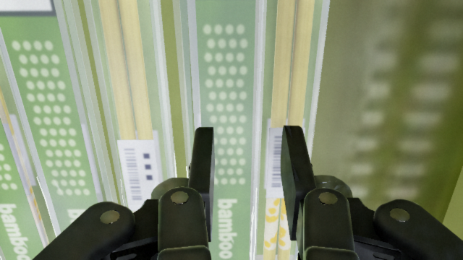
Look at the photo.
Q: How big is the sideways gap from the hand to pixel <458, 136>, and which way, in centimetres?
A: 9.2 cm to the right
Q: Work out how far the gripper fingertips are from pixel <368, 55>. In centimetres, please.
A: 5.9 cm
Q: How far should you strafe to line up with pixel <316, 144>, in centimetres?
A: 3.1 cm to the right
Q: Would the gripper still be short of pixel <316, 144> after advancing 4.3 cm in the direction it points?
A: no
